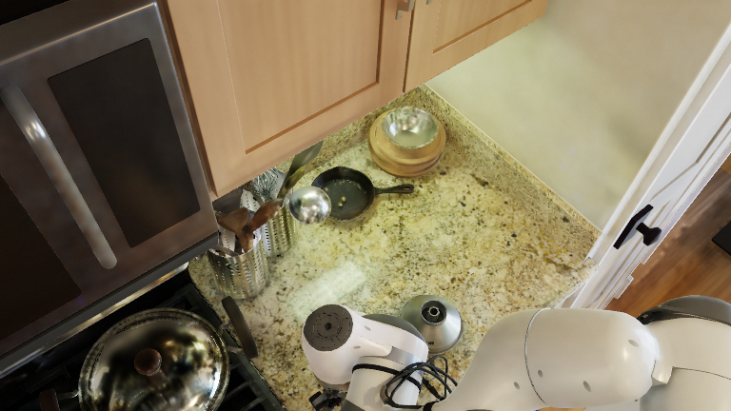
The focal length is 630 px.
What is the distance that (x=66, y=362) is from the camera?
1.258 meters

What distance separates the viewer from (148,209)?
2.367 ft

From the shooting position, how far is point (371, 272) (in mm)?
1431

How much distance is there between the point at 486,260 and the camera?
1463 millimetres

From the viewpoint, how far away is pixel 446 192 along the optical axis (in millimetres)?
1575

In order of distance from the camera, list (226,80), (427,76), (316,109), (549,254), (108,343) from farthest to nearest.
1. (549,254)
2. (108,343)
3. (427,76)
4. (316,109)
5. (226,80)

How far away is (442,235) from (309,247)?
1.039 feet

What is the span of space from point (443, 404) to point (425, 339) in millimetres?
536

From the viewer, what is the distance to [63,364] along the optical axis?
1255 millimetres

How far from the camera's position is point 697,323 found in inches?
26.05

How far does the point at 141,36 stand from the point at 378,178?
1.060 metres

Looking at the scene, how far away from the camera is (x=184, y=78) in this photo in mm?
737

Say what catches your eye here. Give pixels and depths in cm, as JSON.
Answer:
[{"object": "silver metal bowl", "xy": [420, 127], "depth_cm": 158.1}, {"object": "small black frying pan", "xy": [357, 185], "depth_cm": 157.1}, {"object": "silver utensil holder", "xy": [260, 276], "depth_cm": 134.5}, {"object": "silver ladle", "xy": [314, 208], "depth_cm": 124.3}, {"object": "wooden plate", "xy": [411, 169], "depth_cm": 154.6}, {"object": "large pan", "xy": [231, 305], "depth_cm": 122.9}]

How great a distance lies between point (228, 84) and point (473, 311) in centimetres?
82.6

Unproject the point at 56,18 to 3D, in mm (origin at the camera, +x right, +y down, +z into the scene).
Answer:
(-260, -158, 527)

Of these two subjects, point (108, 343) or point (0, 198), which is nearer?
point (0, 198)

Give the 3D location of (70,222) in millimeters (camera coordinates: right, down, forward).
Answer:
(-309, 17, 657)

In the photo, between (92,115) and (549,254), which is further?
(549,254)
